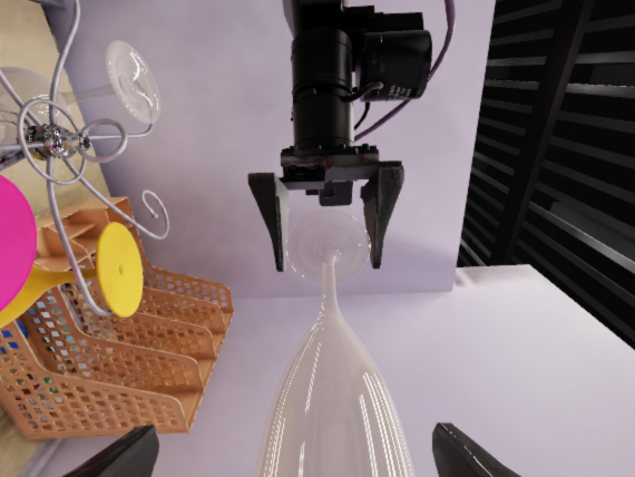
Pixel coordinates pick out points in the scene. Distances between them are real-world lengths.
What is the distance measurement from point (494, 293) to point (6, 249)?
1057 mm

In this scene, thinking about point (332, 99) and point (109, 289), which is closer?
point (109, 289)

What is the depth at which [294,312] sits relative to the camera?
2.912 feet

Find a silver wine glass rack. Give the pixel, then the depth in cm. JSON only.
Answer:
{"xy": [48, 145], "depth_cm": 20.2}

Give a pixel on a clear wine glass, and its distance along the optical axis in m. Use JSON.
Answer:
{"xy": [329, 465], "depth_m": 0.084}

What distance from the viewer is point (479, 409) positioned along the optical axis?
1.982 ft

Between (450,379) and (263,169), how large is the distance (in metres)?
0.656

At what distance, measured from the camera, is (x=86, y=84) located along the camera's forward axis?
0.669 metres

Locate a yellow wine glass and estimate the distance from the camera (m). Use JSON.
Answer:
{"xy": [115, 258], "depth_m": 0.235}

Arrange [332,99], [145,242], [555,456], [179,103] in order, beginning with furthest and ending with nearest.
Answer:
[145,242], [179,103], [555,456], [332,99]

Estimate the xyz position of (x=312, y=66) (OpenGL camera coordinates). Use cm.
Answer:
(-0.5, 14.8, -26.5)

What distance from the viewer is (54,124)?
211 millimetres

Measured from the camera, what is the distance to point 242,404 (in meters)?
0.631

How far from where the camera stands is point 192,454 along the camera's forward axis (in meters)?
0.545

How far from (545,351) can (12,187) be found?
94.8 cm

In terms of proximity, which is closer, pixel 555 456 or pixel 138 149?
pixel 555 456

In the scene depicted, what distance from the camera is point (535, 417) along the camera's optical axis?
58.7 centimetres

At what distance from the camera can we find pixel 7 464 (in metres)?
0.469

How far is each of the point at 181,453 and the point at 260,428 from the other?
14.4 cm

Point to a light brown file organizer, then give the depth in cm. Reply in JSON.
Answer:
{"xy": [158, 391], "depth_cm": 57.4}

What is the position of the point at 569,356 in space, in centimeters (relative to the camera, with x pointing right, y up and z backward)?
(58.3, -27.2, -71.4)
